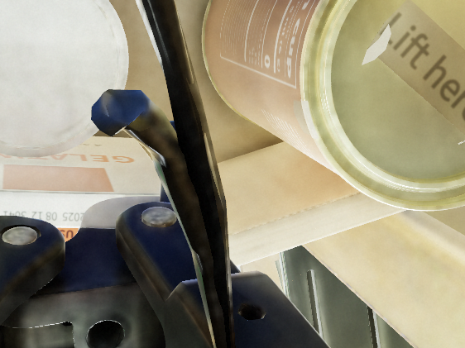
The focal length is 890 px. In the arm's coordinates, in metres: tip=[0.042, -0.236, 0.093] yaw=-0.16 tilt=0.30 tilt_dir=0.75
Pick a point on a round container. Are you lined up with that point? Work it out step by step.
Round container: at (455, 69)
Where the gripper would land: (168, 65)
Error right in the image ≈ 0.057 m
Error up in the image ≈ 0.012 m
Image right, in the arm's axes = (cos(yaw), sin(yaw)) = (cos(-0.16), sin(-0.16)) = (0.987, -0.159)
Image up, in the arm's axes = (-sin(yaw), cos(yaw)) = (0.159, 0.987)
Move = error right · image right + error up · image up = 0.057 · (0.987, -0.159) + 0.012 · (0.159, 0.987) = (0.058, 0.003) m
Goal = tip + move = (0.042, -0.236) + (0.058, 0.003) = (0.100, -0.233) m
Distance to move = √(0.058² + 0.003²) = 0.058 m
Lined up (within 0.02 m)? 0.058 ≥ 0.02, so no
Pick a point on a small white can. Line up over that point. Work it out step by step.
Small white can: at (42, 59)
Where the gripper would land: (168, 65)
Error right in the image ≈ -0.052 m
Error up in the image ≈ 0.006 m
Image right, in the arm's axes = (cos(yaw), sin(yaw)) = (cos(-0.16), sin(-0.16)) = (0.987, -0.159)
Image up, in the arm's axes = (-sin(yaw), cos(yaw)) = (0.159, 0.987)
Move = error right · image right + error up · image up = -0.052 · (0.987, -0.159) + 0.006 · (0.159, 0.987) = (-0.050, 0.014) m
Goal = tip + move = (0.042, -0.236) + (-0.050, 0.014) = (-0.008, -0.222) m
Distance to move = √((-0.050)² + 0.014²) = 0.052 m
Lined up before the move (within 0.02 m)? 0.052 ≥ 0.02, so no
